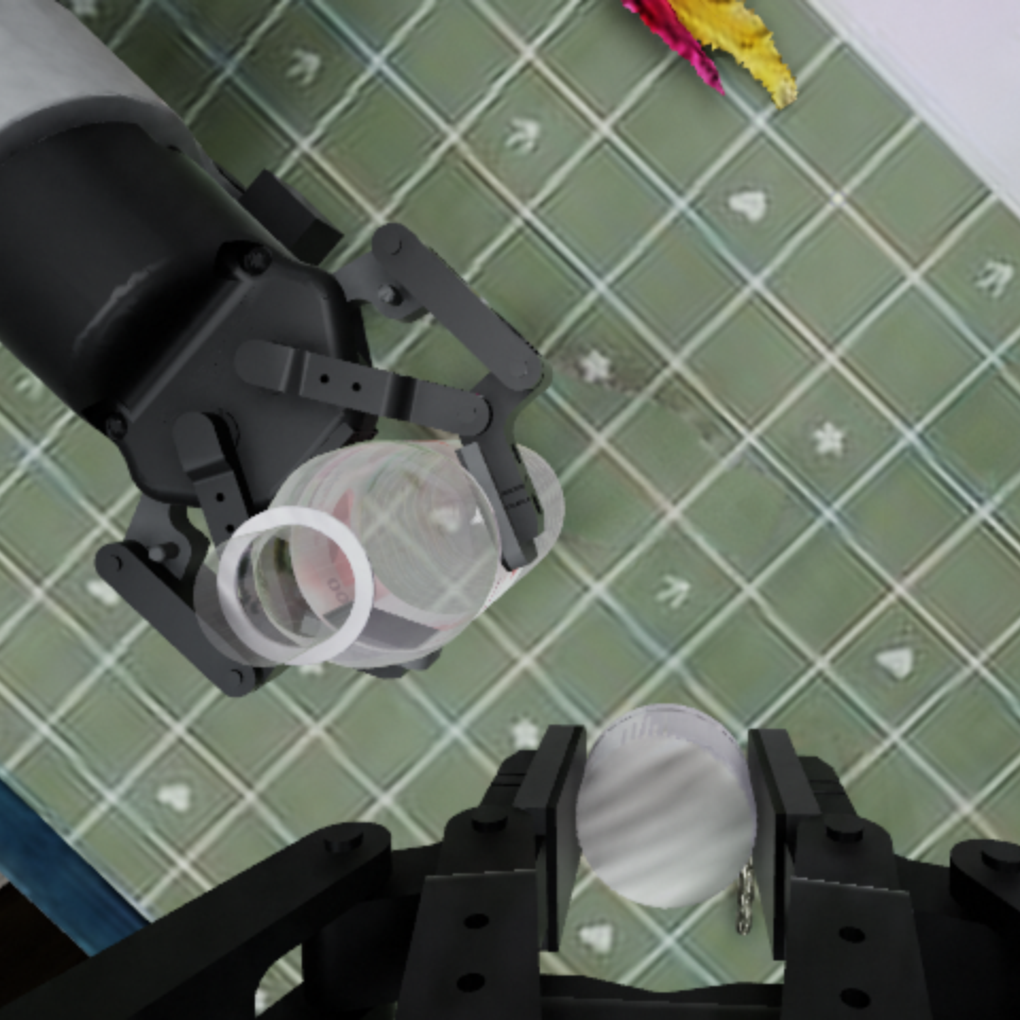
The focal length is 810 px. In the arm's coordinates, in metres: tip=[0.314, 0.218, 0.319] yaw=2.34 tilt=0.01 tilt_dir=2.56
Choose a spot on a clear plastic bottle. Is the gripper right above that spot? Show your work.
Clear plastic bottle: pixel (338, 568)
Spot straight below the gripper: (664, 575)
Offset right in the image ≈ -0.064 m
Offset up in the image ≈ 0.039 m
Image right, in the arm's axes = (cos(yaw), sin(yaw)) = (cos(2.34), sin(2.34)) = (-0.696, 0.718)
Image up, in the arm's axes = (-sin(yaw), cos(yaw)) = (-0.718, -0.696)
Move = offset right · image right + offset up · image up = -0.064 · (-0.696, 0.718) + 0.039 · (-0.718, -0.696) = (0.017, -0.073) m
Goal = tip + move = (0.314, 0.218) + (0.017, -0.073) = (0.331, 0.145) m
Distance to move = √(0.017² + (-0.073)²) = 0.075 m
Lined up (within 0.02 m)? 0.075 ≥ 0.02, so no
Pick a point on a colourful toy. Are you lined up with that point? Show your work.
Colourful toy: pixel (736, 30)
Spot straight below the gripper: (664, 575)
Offset right in the image ≈ 0.030 m
Offset up in the image ≈ 0.237 m
Image right, in the arm's axes = (cos(yaw), sin(yaw)) = (cos(2.34), sin(2.34)) = (-0.696, 0.718)
Image up, in the arm's axes = (-sin(yaw), cos(yaw)) = (-0.718, -0.696)
Move = offset right · image right + offset up · image up = 0.030 · (-0.696, 0.718) + 0.237 · (-0.718, -0.696) = (-0.191, -0.143) m
Goal = tip + move = (0.314, 0.218) + (-0.191, -0.143) = (0.123, 0.075) m
Distance to move = √((-0.191)² + (-0.143)²) = 0.239 m
Lined up (within 0.02 m)? 0.239 ≥ 0.02, so no
